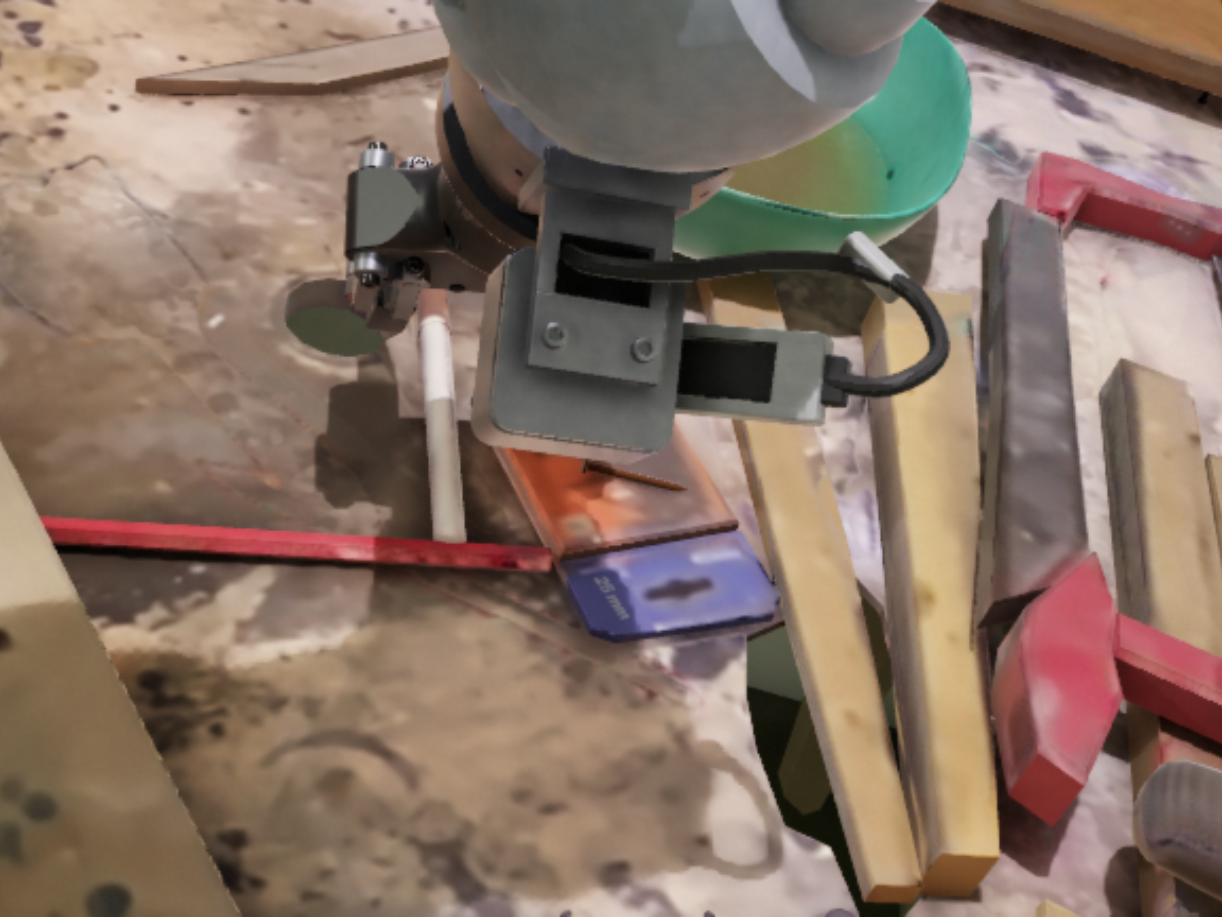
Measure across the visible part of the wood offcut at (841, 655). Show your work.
Physical span ≈ 2.4 cm
Edges: (797, 667), (871, 648)
Apparent span = √((871 − 797)² + (667 − 648)²) = 76 px
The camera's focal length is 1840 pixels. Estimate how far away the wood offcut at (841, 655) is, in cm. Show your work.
Depth = focal length × physical span ÷ apparent span = 1840 × 2.4 ÷ 76 = 58.1 cm
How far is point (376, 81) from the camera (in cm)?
74.7
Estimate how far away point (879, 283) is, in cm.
41.8
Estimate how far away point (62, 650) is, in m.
0.495
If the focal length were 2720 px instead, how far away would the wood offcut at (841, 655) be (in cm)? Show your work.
Depth = focal length × physical span ÷ apparent span = 2720 × 2.4 ÷ 76 = 85.9 cm
